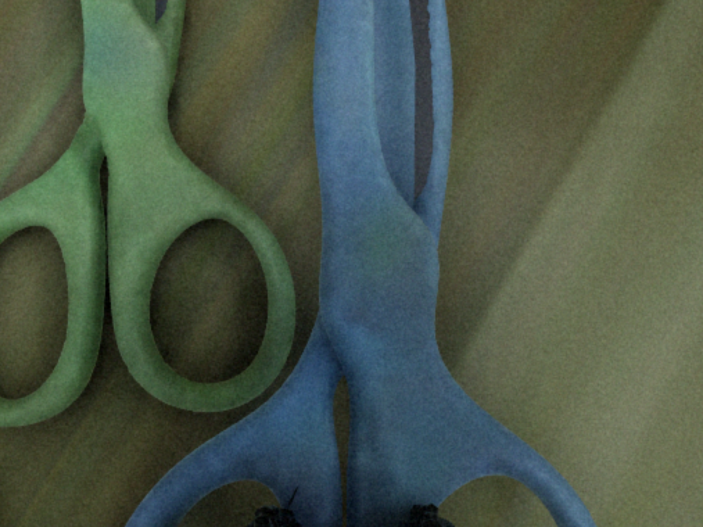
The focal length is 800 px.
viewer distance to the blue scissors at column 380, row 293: 10 centimeters
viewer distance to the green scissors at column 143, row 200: 14 centimeters
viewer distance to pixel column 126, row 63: 14 centimeters
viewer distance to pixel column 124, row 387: 14 centimeters
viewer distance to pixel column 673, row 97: 15 centimeters
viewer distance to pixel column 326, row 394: 10 centimeters
